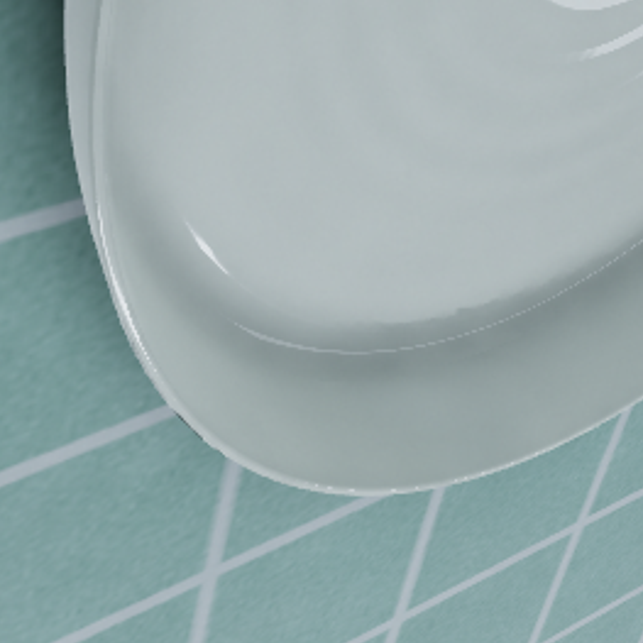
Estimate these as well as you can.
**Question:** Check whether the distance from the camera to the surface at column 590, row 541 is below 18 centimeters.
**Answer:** no

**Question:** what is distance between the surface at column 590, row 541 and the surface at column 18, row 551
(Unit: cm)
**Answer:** 15.3 centimeters

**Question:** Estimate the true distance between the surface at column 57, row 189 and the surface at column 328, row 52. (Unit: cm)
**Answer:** 3.4 centimeters

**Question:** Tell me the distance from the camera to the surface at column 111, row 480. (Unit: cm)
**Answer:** 21.5 centimeters

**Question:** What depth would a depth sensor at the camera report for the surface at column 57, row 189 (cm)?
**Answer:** 17.6 centimeters

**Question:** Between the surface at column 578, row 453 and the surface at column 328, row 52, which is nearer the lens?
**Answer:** the surface at column 328, row 52

